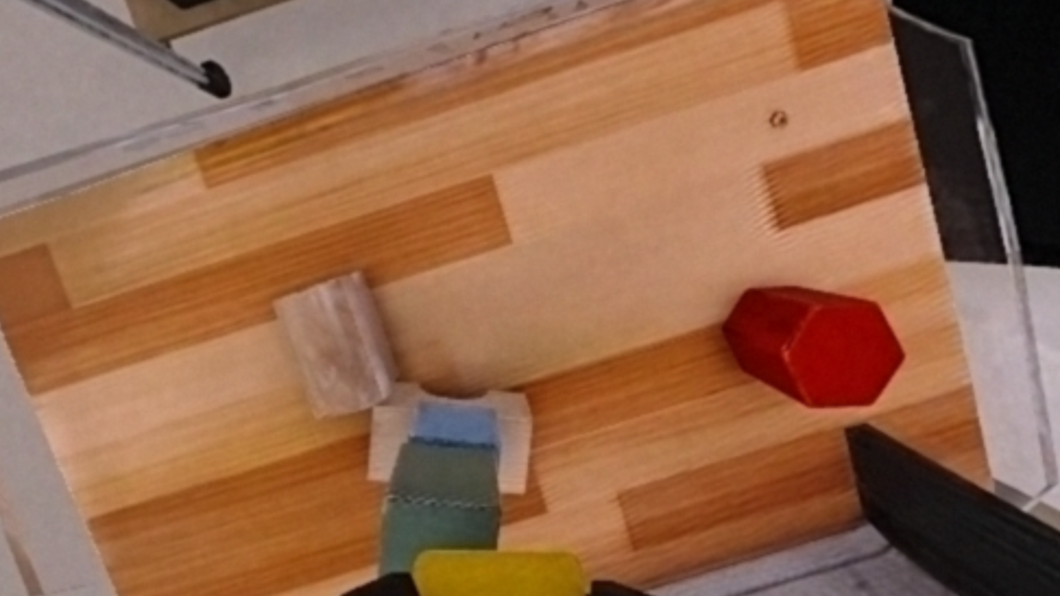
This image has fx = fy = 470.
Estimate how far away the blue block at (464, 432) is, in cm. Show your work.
True size ≈ 3.1 cm
Edge pixels: (414, 418), (501, 443)
Size in pixels = √((501 − 414)² + (443 − 418)²) = 91 px
Distance = focal length × true size / size in pixels = 470 × 3.1 / 91 = 16.0 cm
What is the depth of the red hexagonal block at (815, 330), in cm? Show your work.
True size ≈ 4.3 cm
Edge pixels: (801, 403), (823, 290)
Size in pixels = √((823 − 801)² + (403 − 290)²) = 115 px
Distance = focal length × true size / size in pixels = 470 × 4.3 / 115 = 17.6 cm
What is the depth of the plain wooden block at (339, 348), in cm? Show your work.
True size ≈ 4.9 cm
Edge pixels: (316, 285), (361, 410)
Size in pixels = √((361 − 316)² + (410 − 285)²) = 133 px
Distance = focal length × true size / size in pixels = 470 × 4.9 / 133 = 17.3 cm
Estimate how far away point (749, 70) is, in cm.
19.3
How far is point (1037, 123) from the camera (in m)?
0.310
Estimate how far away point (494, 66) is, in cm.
19.3
